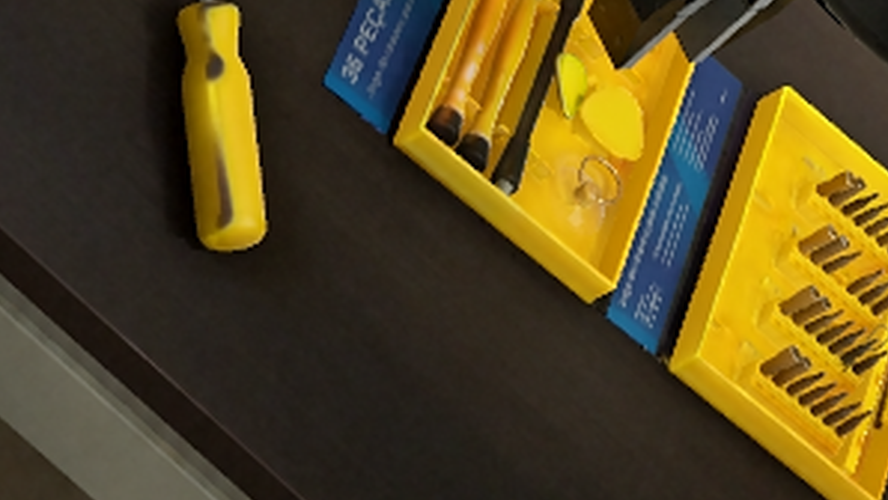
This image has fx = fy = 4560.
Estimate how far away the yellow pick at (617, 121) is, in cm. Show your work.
Actual size ≈ 3.0 cm
Edges: (590, 93), (643, 147)
Apparent size = √((643 - 590)² + (147 - 93)²) = 76 px
Distance = focal length × actual size / apparent size = 4560 × 3.0 / 76 = 180.0 cm
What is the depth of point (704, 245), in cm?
178.0
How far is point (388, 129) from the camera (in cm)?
169.1
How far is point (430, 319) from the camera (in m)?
1.666
